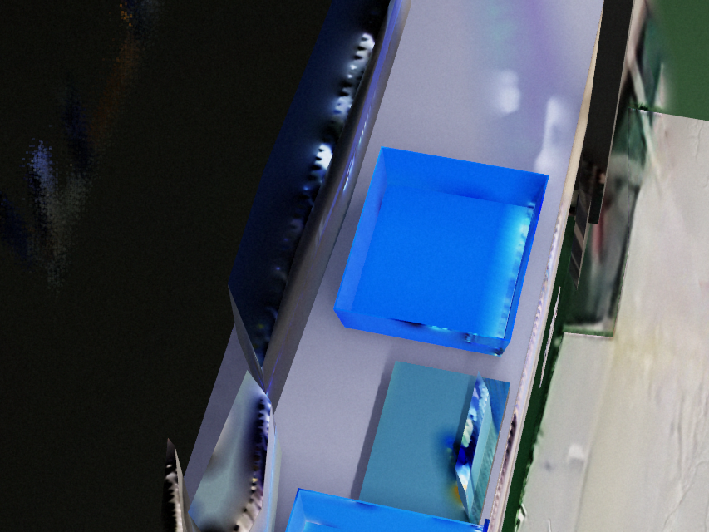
The range from the camera to the spot at pixel (489, 450) is 2.19 meters.
Along the camera's viewing axis, the spot at pixel (253, 53) is 3.16 meters out.
In this image, the spot at pixel (25, 317) is behind the spot at pixel (371, 232) by roughly 0.43 meters.
A straight line from the spot at pixel (489, 450) to the spot at pixel (25, 317) would be 1.01 meters long.
The distance from the spot at pixel (125, 175) to the spot at pixel (504, 403) is 1.06 meters.
In camera coordinates, the spot at pixel (192, 222) has a depth of 2.95 meters.
The picture puts the spot at pixel (125, 175) at a depth of 3.01 meters.
Along the camera's viewing axis, the spot at pixel (504, 403) is 2.22 meters out.
